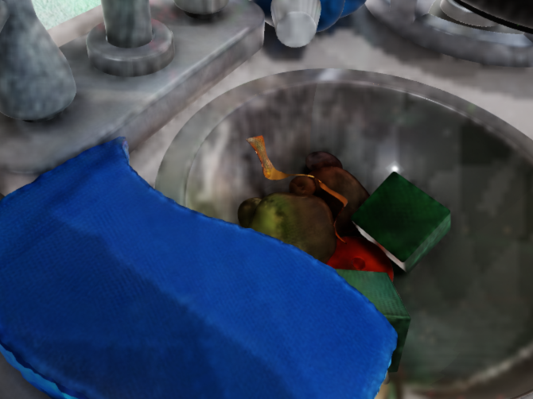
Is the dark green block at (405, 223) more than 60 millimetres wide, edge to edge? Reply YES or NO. NO.
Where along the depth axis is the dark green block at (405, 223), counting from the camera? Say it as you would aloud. One hundred eighty-six millimetres.
